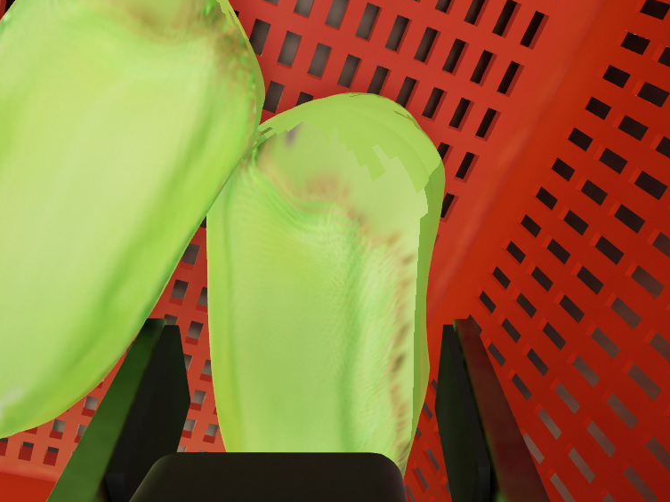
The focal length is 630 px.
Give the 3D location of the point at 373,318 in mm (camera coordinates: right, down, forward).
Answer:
(8, 13, 126)

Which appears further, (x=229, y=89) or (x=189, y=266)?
(x=189, y=266)

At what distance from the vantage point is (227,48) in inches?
4.16

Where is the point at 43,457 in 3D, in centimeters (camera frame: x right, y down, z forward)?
(-9.0, 6.4, 19.6)

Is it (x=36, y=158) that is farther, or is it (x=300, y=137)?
(x=300, y=137)

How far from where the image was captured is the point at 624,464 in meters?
0.12

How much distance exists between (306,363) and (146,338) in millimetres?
34

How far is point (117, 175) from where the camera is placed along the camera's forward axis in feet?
0.34

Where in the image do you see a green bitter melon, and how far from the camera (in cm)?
[122,107], 9.9 cm

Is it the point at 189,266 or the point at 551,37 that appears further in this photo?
the point at 189,266

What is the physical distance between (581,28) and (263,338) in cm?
10.0

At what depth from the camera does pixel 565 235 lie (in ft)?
0.47

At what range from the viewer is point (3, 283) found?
0.11m

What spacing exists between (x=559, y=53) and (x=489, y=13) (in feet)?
0.07

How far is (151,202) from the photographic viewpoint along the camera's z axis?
0.11 m

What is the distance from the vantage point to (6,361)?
120mm

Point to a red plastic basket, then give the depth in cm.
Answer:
(526, 115), 15.4 cm

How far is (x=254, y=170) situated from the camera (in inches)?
4.73

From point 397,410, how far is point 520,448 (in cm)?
4.1
